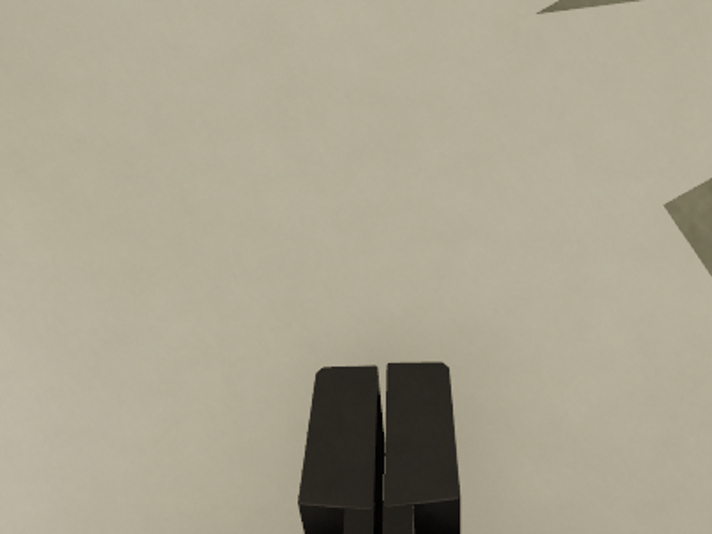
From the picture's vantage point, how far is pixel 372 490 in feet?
0.335

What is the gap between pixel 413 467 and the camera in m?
0.103

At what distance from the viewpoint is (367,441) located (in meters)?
0.107

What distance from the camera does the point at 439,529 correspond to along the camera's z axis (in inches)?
4.09

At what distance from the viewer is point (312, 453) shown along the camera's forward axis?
10.6cm

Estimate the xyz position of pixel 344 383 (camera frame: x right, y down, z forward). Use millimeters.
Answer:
(-1, 14, 113)

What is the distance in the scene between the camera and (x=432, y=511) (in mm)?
101

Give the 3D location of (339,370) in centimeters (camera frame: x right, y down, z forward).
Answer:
(-0.2, 1.2, 11.4)

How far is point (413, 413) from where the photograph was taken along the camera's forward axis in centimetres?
10.8

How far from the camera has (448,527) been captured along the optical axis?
104mm

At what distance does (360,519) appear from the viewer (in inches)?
3.93
